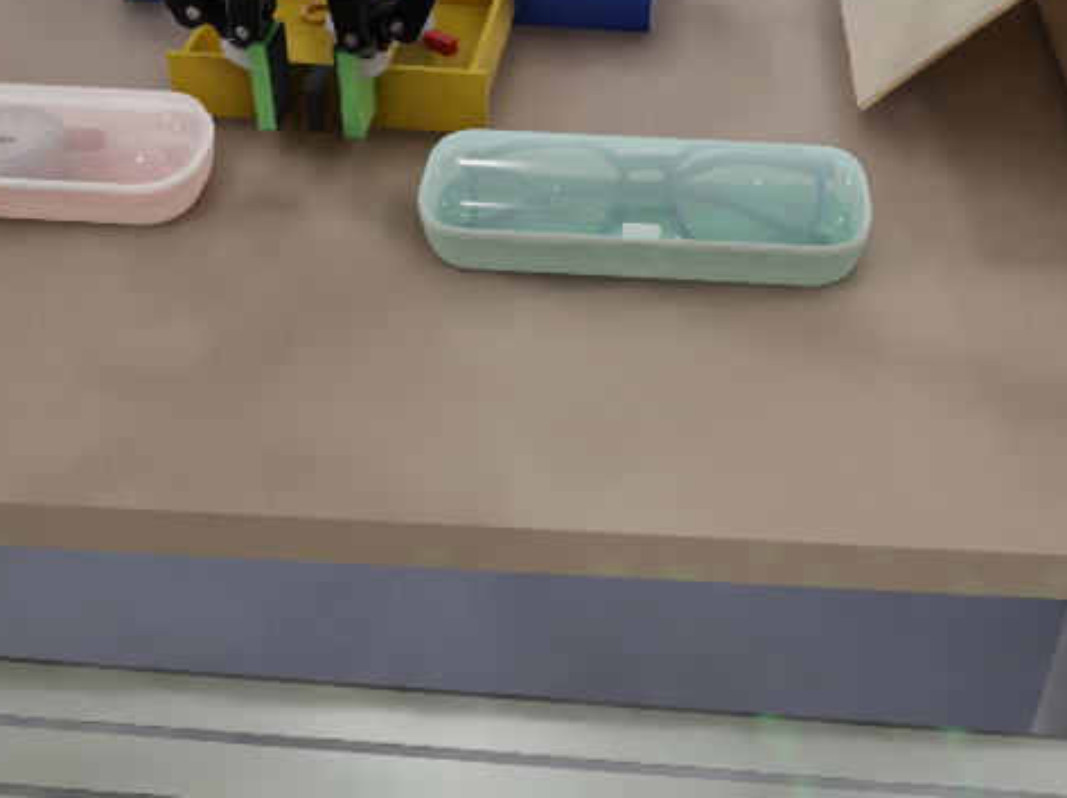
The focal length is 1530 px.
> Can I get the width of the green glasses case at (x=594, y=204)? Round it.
Somewhere near 0.05 m.
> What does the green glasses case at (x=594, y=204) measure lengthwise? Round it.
I'd guess 0.16 m.
